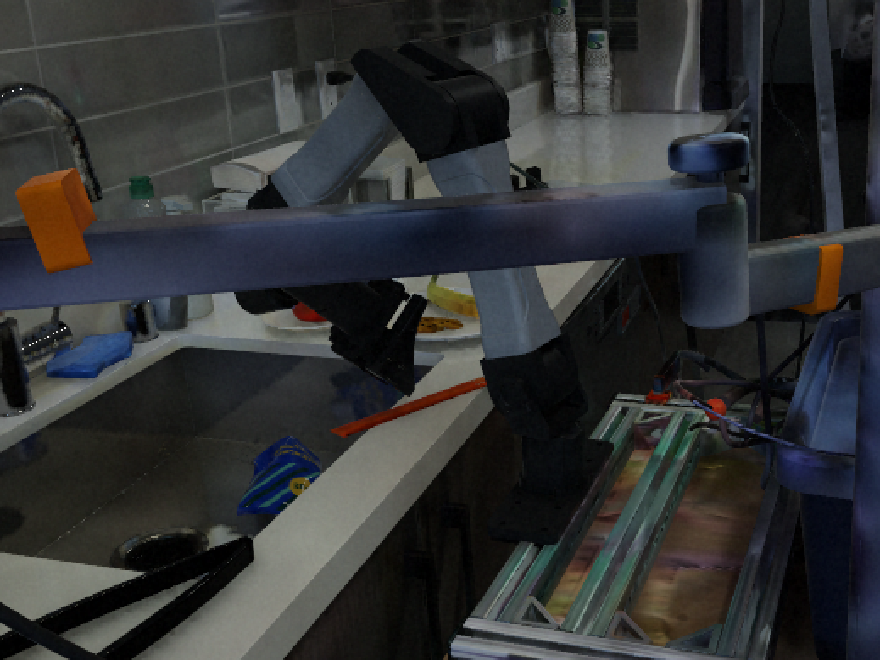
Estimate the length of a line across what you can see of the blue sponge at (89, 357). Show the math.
True size: about 11.8 cm
Opposite edges: (57, 378), (130, 332)
Apparent size = sqrt((130 - 57)^2 + (378 - 332)^2) = 86 px
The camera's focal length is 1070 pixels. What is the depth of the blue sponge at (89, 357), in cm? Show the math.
Distance = focal length * true size / apparent size = 1070 * 11.8 / 86 = 146.8 cm
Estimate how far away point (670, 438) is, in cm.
116.7
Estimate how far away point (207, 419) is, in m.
1.587
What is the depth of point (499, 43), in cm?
306.5
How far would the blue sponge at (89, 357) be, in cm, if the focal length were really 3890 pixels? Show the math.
Distance = focal length * true size / apparent size = 3890 * 11.8 / 86 = 533.7 cm
